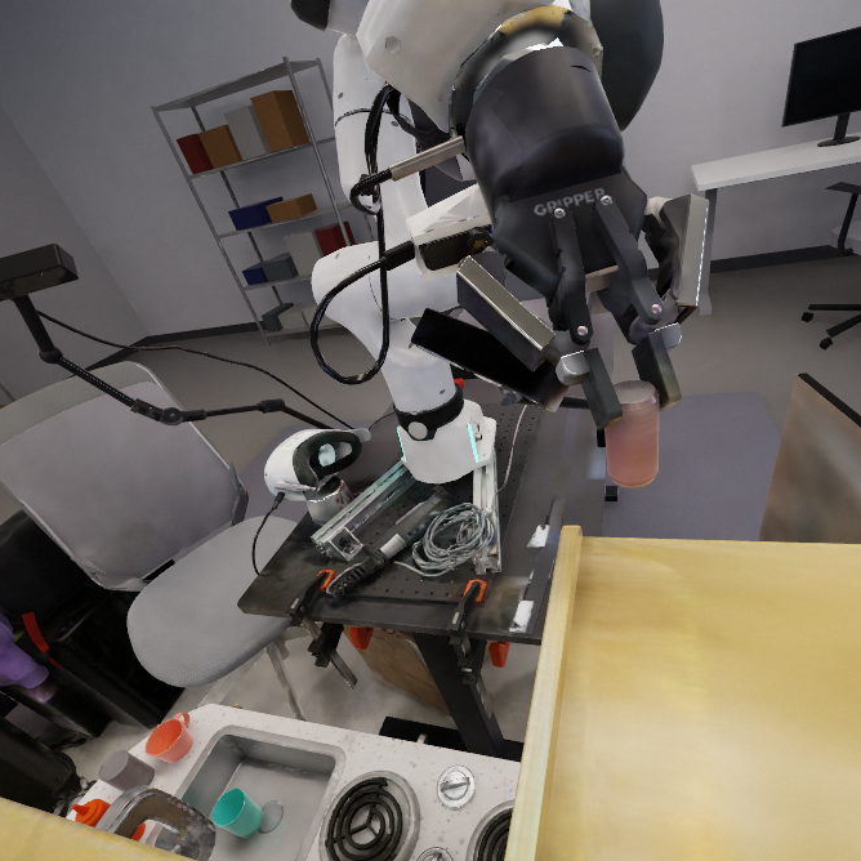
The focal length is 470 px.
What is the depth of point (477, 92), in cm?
23.8
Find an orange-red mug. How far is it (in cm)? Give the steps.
Location: (170, 735)
Edge pixels: (159, 725), (186, 753)
Size in the image = √((186 - 159)² + (753 - 725)²) = 39 px
Physical size ≈ 6.5 cm
Distance = focal length × physical size / size in the image = 470 × 6.5 / 39 = 78.3 cm
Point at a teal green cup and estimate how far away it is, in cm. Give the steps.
Location: (241, 817)
Edge pixels: (219, 798), (255, 833)
Size in the image = √((255 - 219)² + (833 - 798)²) = 50 px
Physical size ≈ 7.7 cm
Distance = focal length × physical size / size in the image = 470 × 7.7 / 50 = 72.4 cm
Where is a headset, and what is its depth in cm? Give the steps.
Location: (329, 456)
Edge pixels: (291, 436), (329, 479)
Size in the image = √((329 - 291)² + (479 - 436)²) = 57 px
Physical size ≈ 11.1 cm
Distance = focal length × physical size / size in the image = 470 × 11.1 / 57 = 91.5 cm
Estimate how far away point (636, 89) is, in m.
0.32
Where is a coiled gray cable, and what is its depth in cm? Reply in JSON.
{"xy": [427, 538], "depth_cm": 76.6}
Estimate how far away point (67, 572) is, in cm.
132.1
